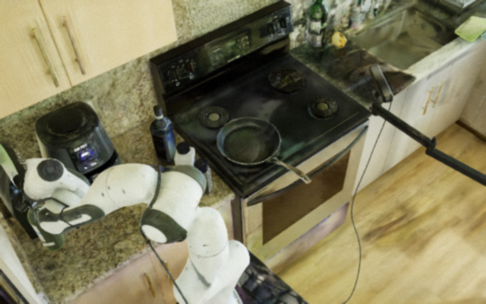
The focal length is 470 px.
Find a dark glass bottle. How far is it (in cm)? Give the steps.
Position in the image: (165, 141)
Edges: (152, 142), (174, 136)
Span in the image = √((174 − 152)² + (142 − 136)²) = 23 px
Physical span ≈ 9.6 cm
Depth = focal length × physical span ÷ span in the image = 470 × 9.6 ÷ 23 = 196.2 cm
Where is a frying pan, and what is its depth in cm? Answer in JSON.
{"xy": [238, 140], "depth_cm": 207.7}
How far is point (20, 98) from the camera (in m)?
1.446
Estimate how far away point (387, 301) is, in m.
2.594
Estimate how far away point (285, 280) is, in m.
2.694
